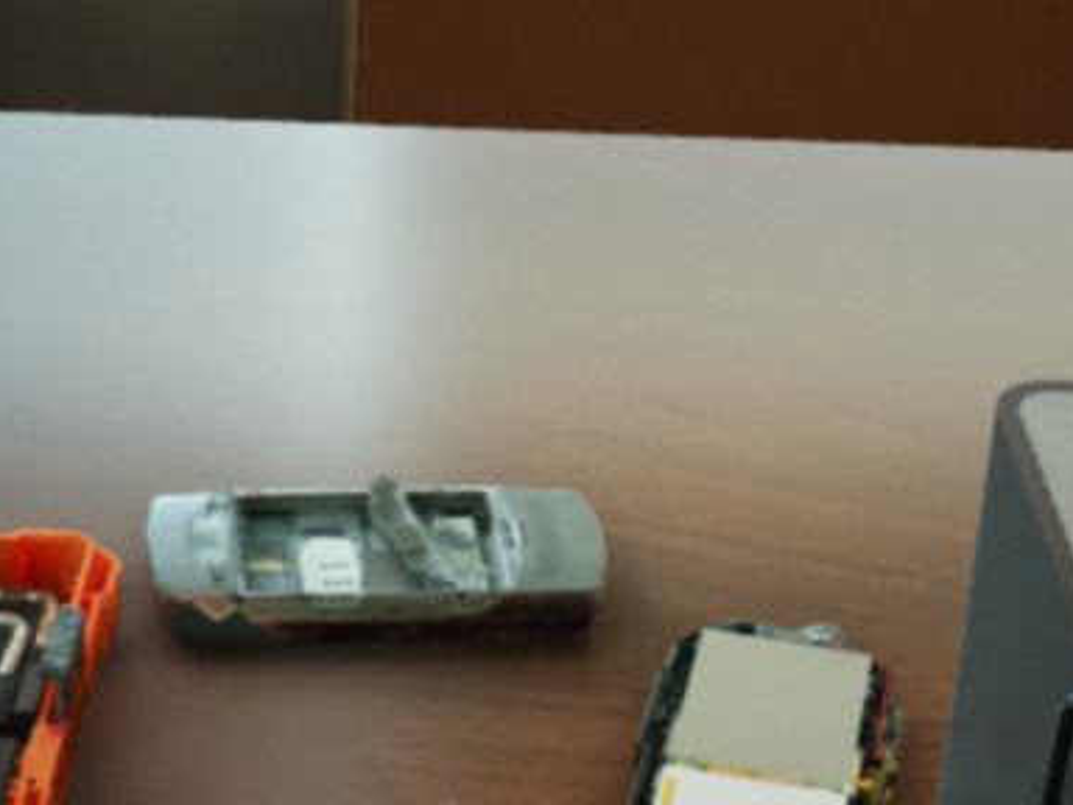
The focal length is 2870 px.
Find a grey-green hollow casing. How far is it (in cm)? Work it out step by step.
Position in the image: (311, 540)
Edge pixels: (145, 569), (606, 562)
Size in the image = sqrt((606 - 145)^2 + (569 - 562)^2) = 461 px
Real size ≈ 10.9 cm
Distance = focal length * real size / size in the image = 2870 * 10.9 / 461 = 67.9 cm
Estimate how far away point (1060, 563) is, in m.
0.430
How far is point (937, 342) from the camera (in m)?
0.836
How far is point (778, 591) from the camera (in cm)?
71.7
